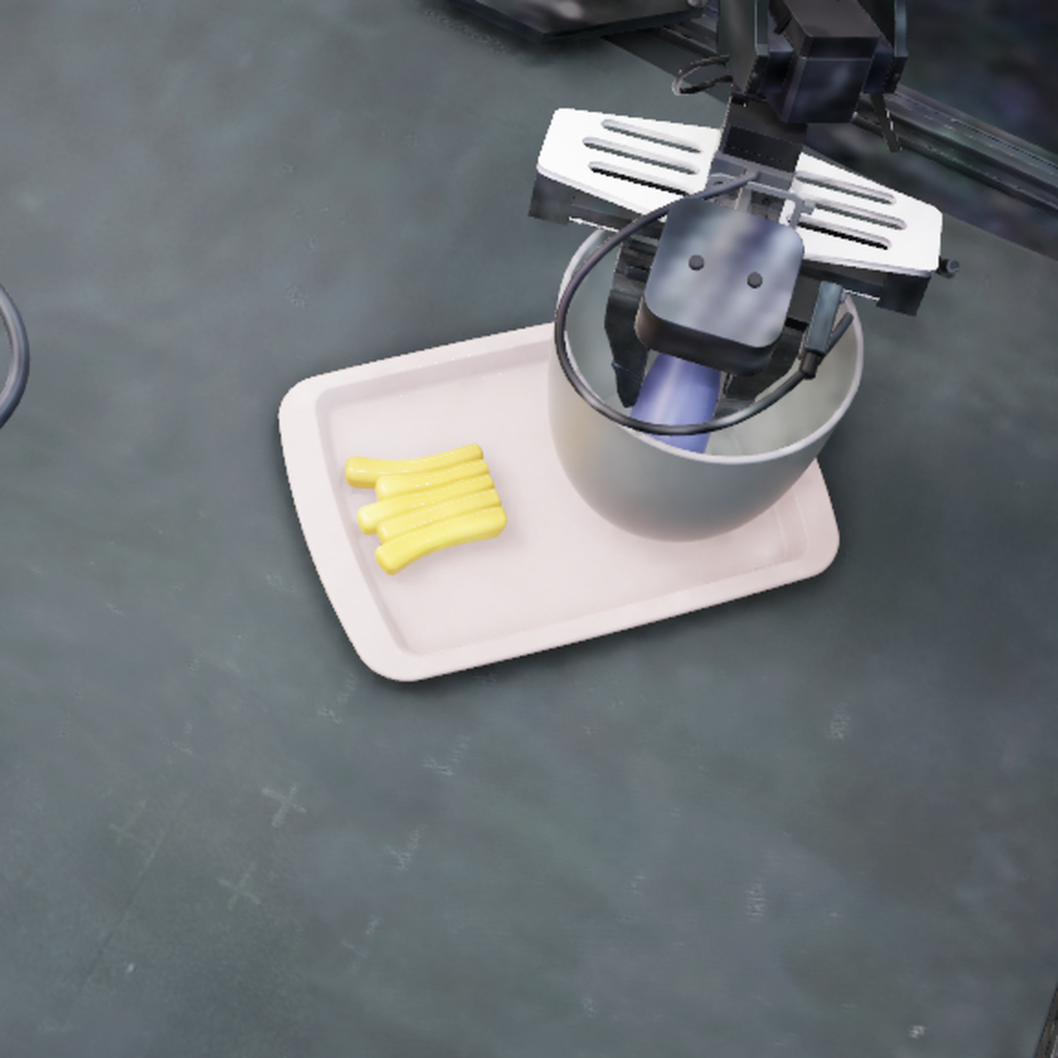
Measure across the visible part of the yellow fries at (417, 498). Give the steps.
Physical size ≈ 6.1 cm
Edges: (356, 521), (490, 472)
Size in pixels = √((490 - 356)² + (521 - 472)²) = 143 px
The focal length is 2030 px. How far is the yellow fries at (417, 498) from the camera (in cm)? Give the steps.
Depth = focal length · physical size / size in pixels = 2030 · 6.1 / 143 = 86.6 cm
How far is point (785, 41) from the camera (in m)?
0.678
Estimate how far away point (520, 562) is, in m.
0.856
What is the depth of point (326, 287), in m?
0.909
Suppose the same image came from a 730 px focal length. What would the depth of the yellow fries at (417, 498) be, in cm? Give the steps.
Depth = focal length · physical size / size in pixels = 730 · 6.1 / 143 = 31.1 cm
